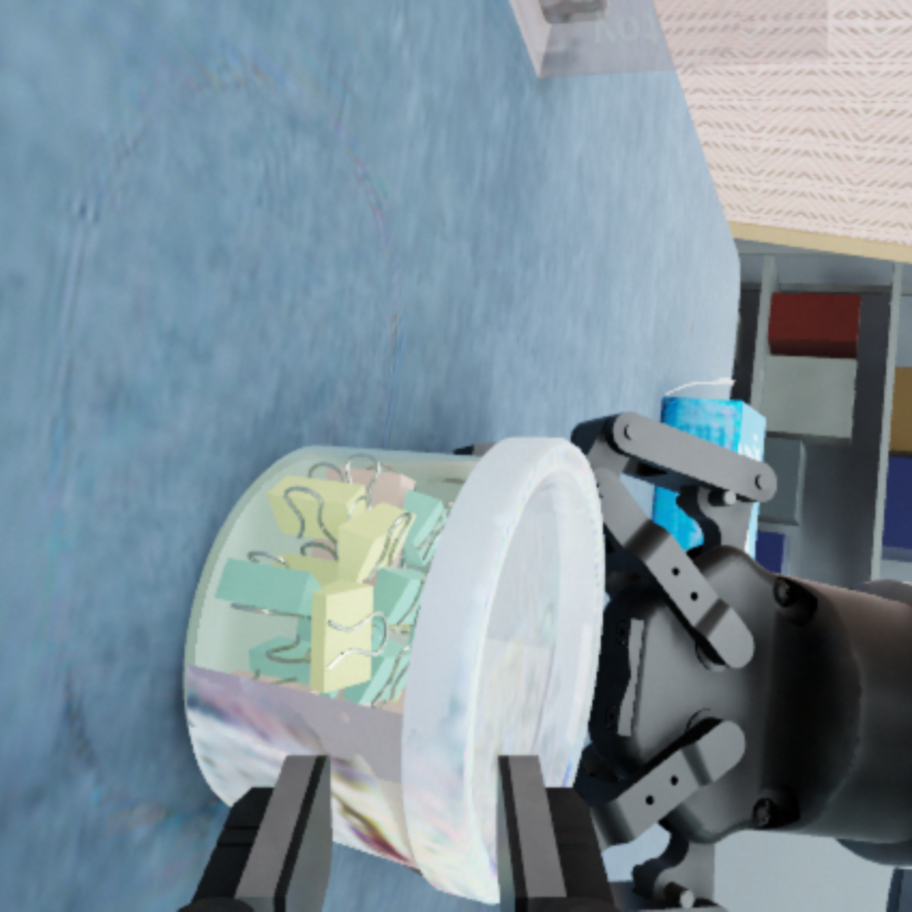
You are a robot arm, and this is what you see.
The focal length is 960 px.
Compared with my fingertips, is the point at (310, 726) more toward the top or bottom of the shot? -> top
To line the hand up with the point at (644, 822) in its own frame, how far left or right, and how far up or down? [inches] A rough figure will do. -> 2 in right / 2 in down
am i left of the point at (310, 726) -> no
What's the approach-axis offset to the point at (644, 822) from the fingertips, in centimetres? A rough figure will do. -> 9 cm
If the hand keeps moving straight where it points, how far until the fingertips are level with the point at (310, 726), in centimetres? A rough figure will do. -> 3 cm
